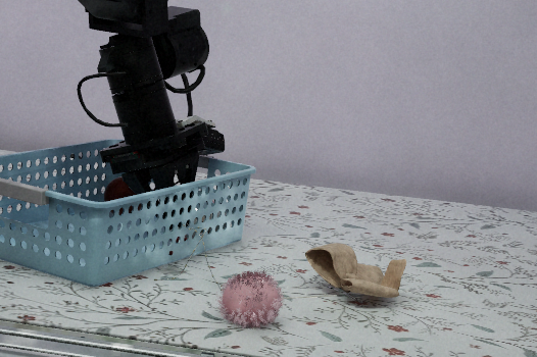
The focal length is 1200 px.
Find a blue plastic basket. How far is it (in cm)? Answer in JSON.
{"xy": [86, 251], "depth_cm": 112.7}
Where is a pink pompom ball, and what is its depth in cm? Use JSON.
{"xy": [241, 302], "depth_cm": 104.2}
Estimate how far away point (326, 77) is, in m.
1.670
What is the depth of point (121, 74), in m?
1.235
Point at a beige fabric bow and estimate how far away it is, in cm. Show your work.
Pixel: (335, 257)
Endpoints: (309, 262), (400, 285)
Size in the image = sqrt((400 - 309)^2 + (285 - 262)^2) = 94 px
True size: about 8.9 cm
Distance from the camera = focal length * true size / size in the image = 1200 * 8.9 / 94 = 113.6 cm
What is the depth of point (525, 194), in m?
1.635
